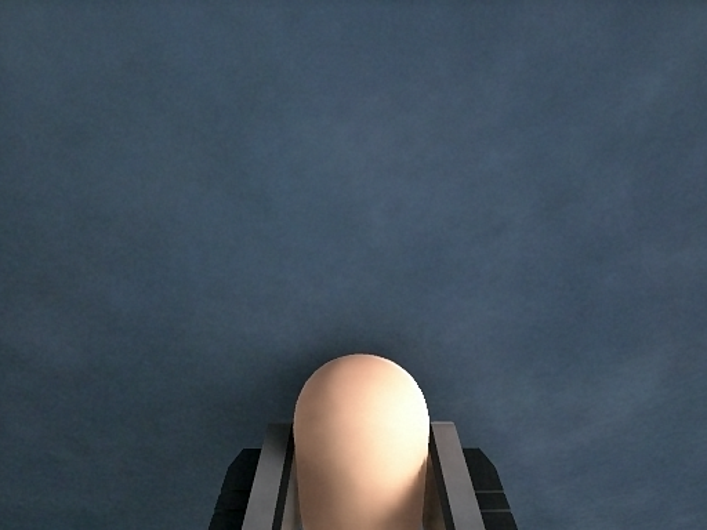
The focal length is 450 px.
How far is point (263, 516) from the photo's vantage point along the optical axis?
0.078m

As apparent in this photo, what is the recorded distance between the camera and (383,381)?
0.086 m

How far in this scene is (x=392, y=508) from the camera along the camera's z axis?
87 mm

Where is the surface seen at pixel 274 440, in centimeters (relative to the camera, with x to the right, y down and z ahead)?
(-1.6, 3.6, 9.3)

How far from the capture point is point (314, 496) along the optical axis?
0.291ft

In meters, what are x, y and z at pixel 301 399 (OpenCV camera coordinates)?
(-0.010, 0.027, 0.089)

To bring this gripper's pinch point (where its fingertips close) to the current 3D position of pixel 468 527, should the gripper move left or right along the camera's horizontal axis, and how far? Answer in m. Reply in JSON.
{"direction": "right", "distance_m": 0.018}

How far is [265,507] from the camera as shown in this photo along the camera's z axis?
0.260ft

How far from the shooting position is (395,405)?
83 millimetres

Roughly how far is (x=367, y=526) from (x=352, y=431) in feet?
0.071

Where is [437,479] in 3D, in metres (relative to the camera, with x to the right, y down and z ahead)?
(0.016, 0.040, 0.085)

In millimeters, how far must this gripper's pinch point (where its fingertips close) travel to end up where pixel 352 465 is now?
20

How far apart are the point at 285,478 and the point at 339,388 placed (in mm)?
20

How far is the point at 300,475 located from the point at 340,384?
23 mm

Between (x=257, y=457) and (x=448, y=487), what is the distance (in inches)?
1.54

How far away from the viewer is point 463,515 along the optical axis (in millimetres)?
78

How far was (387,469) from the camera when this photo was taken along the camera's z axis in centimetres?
8.3

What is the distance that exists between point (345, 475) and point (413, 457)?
0.043ft

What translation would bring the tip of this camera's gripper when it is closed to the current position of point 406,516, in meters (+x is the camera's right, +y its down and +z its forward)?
(0.009, 0.004, -0.009)

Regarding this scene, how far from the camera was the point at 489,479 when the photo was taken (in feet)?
0.293
